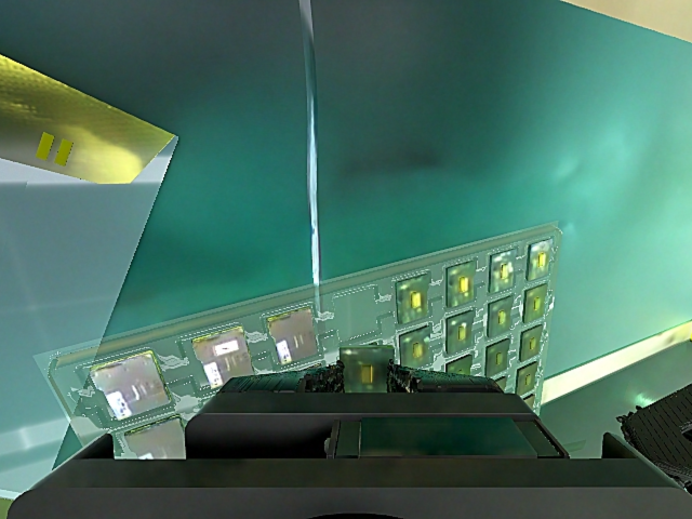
Pixel (527,348) and the silver module seen at (134,390): which is further from the camera?
pixel (527,348)
How much larger is the depth of pixel (393,348) than that of pixel (384,394), in mm? Leave out the unit.
69
Does pixel (239,439) lie farther from the camera than the clear plastic module tray seen at (347,316)? True or false?
false
Find the real distance, not the image one, between the silver module seen at (134,390) and the clear plastic module tray seen at (347,316). Measure in mm. Leave out the unit.
111
Say the depth of pixel (41,91). Measure in mm. Leave out the unit.
127
Camera-to-pixel (530,329) range, in mm? Leave out the unit.
263
